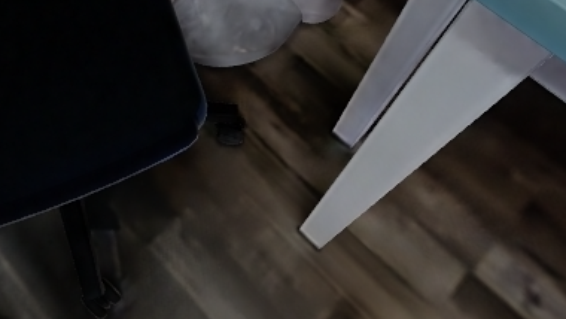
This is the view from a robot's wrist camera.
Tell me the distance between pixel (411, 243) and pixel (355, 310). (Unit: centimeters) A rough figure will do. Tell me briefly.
The distance of pixel (411, 243) from pixel (355, 310) is about 17 centimeters.
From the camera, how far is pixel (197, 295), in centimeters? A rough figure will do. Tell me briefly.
The distance between the lens and pixel (197, 295) is 89 centimeters.
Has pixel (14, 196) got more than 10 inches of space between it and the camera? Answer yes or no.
yes
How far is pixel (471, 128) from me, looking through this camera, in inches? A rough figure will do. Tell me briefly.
Pixel (471, 128) sits 42 inches from the camera.
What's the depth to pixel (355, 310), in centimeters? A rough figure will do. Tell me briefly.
Along the camera's viewing axis, pixel (355, 310) is 92 centimeters out.
